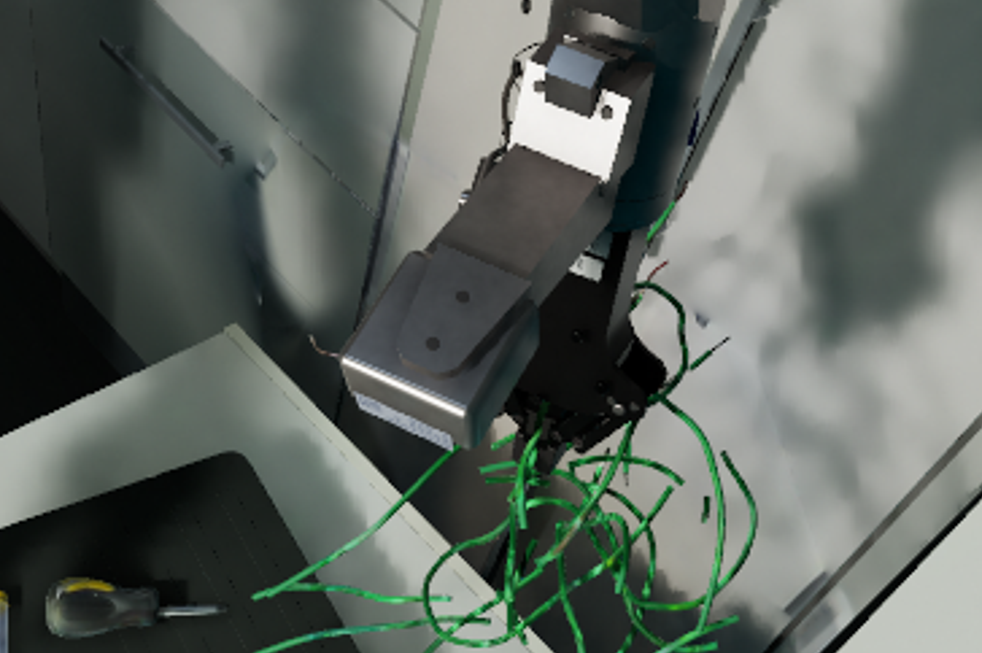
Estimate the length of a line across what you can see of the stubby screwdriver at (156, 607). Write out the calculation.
Real size ~ 9.9 cm
Edge pixels: (45, 607), (226, 607)
Size in the image = 226 - 45 = 181 px
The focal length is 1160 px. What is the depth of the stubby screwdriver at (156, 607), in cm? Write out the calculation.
Depth = focal length * real size / size in the image = 1160 * 9.9 / 181 = 63.4 cm
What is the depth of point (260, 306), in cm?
130.9
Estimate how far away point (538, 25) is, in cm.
81.5
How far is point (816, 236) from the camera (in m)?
0.76
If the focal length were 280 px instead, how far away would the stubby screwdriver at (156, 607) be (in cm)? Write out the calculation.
Depth = focal length * real size / size in the image = 280 * 9.9 / 181 = 15.3 cm
